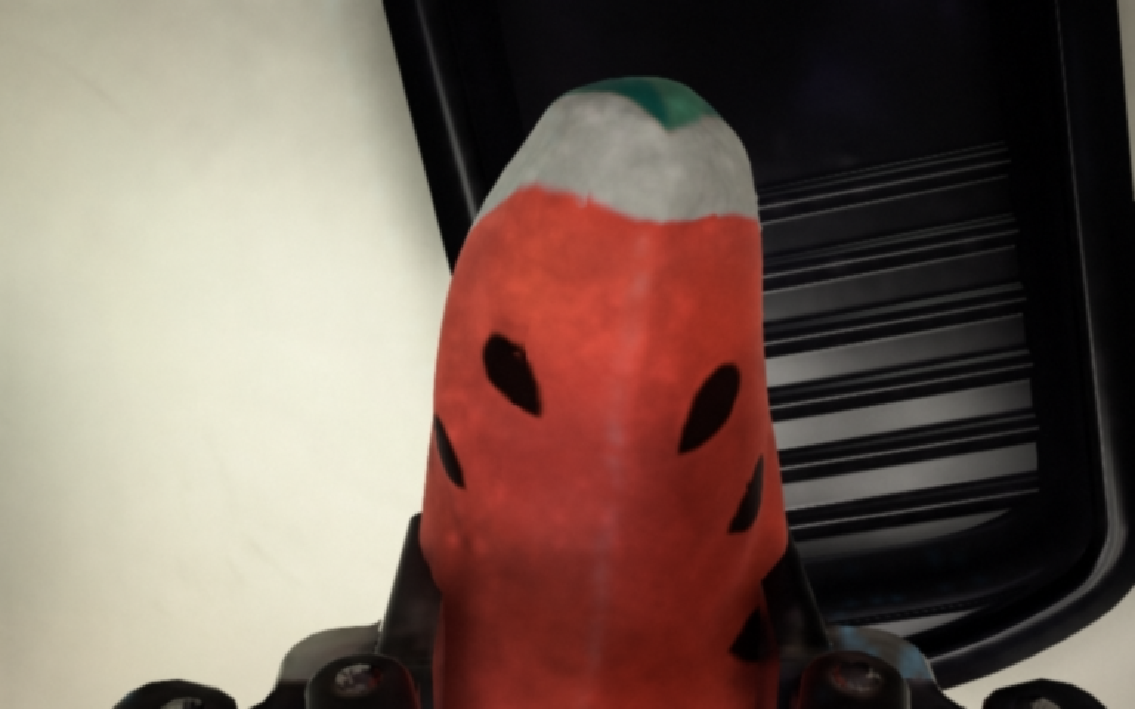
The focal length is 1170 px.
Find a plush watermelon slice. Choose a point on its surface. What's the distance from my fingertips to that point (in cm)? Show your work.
Where the fingertips would meet: pixel (596, 557), depth: about 17.8 cm
Plush watermelon slice: pixel (575, 387), depth: about 12.4 cm
Ahead = object depth - fingertip depth = 12.4 - 17.8 = -5.4 cm
Right of the fingertips: about -0.4 cm
Down from the fingertips: about -2.7 cm
Total distance = sqrt(ahead^2 + right^2 + down^2) = sqrt((-5.4)^2 + (-0.4)^2 + (-2.7)^2) = 6.1 cm
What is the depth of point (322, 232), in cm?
30.7
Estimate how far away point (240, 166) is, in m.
0.304
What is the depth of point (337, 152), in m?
0.300
